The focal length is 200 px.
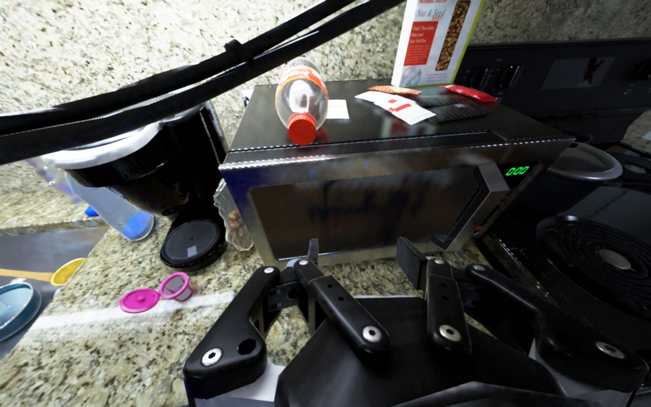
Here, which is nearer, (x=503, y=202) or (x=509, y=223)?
(x=503, y=202)

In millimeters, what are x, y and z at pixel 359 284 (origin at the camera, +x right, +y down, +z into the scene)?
(72, 173, 423)

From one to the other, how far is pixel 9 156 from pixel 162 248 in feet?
1.64

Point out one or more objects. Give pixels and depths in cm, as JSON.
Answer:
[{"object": "packet", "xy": [448, 101], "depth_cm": 36.5}, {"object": "pink reusable coffee pod", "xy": [143, 299], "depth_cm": 34.5}, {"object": "bottle", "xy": [300, 78], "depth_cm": 24.3}, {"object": "coffee maker drip tray", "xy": [187, 243], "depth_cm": 45.4}]

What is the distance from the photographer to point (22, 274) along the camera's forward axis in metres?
0.56

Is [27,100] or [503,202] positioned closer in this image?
[503,202]

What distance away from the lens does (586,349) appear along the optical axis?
0.206 ft

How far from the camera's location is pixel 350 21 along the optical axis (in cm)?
7.4

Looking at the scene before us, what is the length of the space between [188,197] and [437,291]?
451mm

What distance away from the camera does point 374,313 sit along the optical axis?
3.16 inches

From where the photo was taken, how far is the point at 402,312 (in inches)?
3.19

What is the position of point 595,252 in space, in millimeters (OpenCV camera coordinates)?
(543, 99, 400)

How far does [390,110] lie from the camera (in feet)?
1.10

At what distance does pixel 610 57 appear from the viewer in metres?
0.55

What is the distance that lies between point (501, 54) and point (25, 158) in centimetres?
79.3

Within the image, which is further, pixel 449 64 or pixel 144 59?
pixel 144 59

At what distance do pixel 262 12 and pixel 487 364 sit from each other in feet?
2.09

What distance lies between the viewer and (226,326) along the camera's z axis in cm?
7.2
